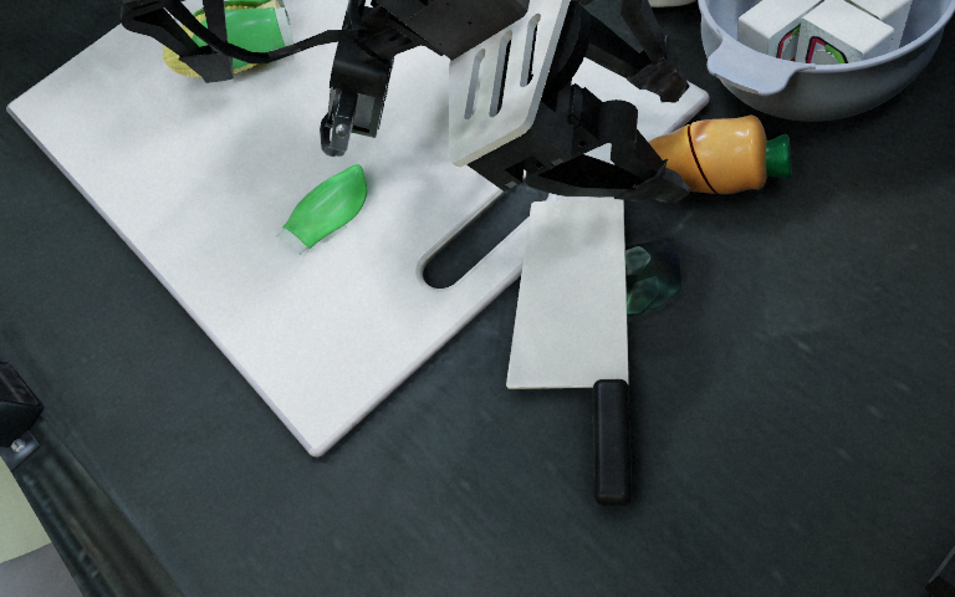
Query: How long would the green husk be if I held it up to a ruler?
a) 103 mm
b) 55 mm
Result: b)
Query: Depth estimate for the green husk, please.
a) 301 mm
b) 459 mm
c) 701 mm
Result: b)
